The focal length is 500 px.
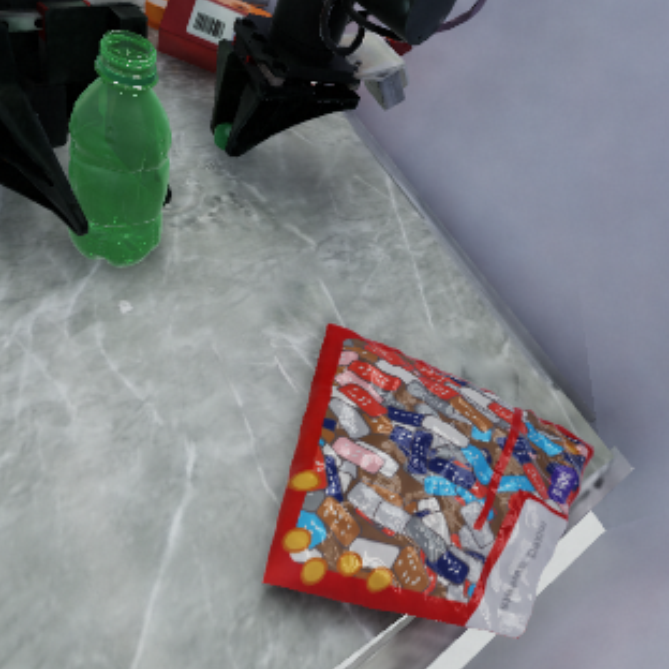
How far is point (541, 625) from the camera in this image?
0.375 meters

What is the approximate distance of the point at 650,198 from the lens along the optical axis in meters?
0.385

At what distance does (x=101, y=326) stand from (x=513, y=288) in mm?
385

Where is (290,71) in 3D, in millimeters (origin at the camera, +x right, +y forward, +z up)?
(-33, 368, 205)

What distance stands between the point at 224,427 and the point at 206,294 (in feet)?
0.351

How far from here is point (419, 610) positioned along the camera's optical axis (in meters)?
0.279

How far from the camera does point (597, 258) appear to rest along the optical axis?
1.419 feet

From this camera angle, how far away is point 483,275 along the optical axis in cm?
52.8

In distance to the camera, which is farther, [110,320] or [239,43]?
[239,43]

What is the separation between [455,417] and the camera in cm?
35.8

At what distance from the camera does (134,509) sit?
0.952ft

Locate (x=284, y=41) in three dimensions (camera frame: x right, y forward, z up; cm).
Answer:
(-3.9, 37.0, 23.0)

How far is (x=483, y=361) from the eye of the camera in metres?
0.454

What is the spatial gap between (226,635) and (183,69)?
523 mm

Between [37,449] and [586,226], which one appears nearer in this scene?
[37,449]

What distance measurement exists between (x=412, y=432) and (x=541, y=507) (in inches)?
3.87

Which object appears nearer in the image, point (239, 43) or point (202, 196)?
point (239, 43)
